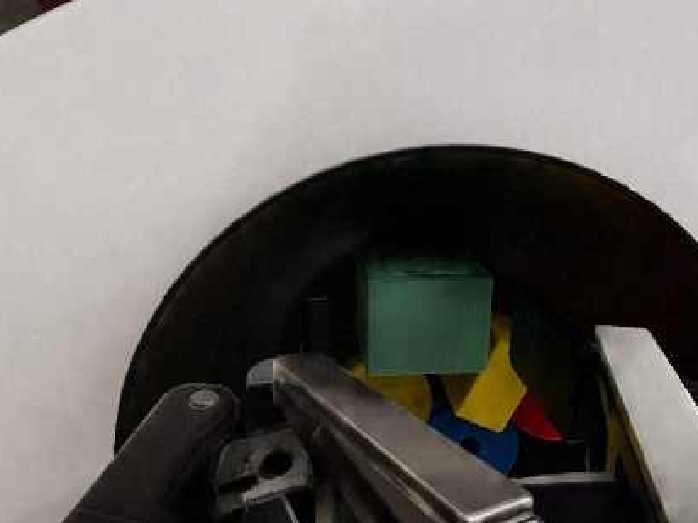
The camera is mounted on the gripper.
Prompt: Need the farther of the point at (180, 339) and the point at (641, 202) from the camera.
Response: The point at (180, 339), by depth.

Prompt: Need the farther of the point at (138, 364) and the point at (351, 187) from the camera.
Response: The point at (351, 187), by depth.

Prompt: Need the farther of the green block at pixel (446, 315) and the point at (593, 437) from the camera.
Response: The green block at pixel (446, 315), by depth.

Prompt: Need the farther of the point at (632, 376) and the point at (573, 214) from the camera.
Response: The point at (573, 214), by depth.

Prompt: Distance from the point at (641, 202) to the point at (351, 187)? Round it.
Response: My estimate is 3 inches.

